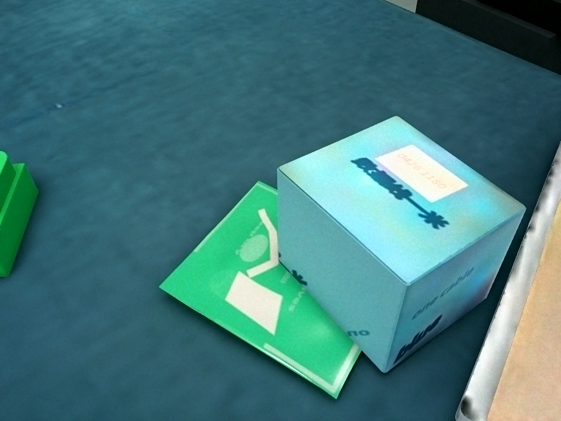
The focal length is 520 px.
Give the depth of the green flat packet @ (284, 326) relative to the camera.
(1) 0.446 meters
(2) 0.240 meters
(2) 0.240 meters
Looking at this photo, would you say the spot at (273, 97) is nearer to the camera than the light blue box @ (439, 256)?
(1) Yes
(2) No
(2) No
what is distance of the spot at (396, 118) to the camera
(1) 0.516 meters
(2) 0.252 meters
(2) 0.252 meters
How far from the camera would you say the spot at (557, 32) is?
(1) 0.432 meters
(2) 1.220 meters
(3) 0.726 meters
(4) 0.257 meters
(1) 0.432 meters
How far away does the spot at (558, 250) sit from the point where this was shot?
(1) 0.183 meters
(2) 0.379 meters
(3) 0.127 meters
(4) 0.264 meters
(4) 0.264 meters
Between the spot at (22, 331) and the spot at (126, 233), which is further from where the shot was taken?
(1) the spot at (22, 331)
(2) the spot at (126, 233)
(2) the spot at (126, 233)
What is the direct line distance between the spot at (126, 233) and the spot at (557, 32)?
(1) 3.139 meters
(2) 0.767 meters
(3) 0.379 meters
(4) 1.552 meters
(3) 0.379 meters
